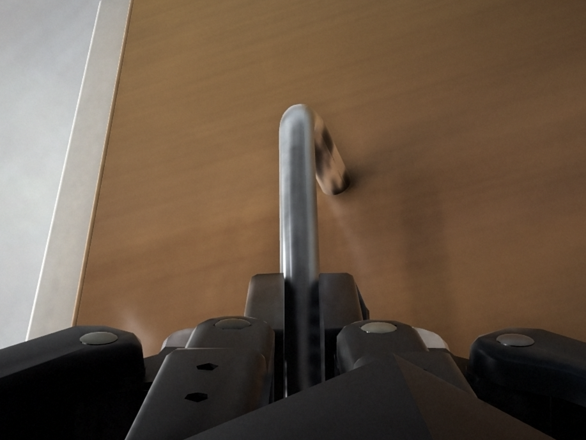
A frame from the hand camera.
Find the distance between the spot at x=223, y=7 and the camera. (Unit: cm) 31.1 cm
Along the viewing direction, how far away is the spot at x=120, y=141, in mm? 284 mm
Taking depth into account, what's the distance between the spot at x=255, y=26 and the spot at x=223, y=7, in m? 0.020 m
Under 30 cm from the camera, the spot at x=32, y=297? No
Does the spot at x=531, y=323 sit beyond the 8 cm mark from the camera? Yes
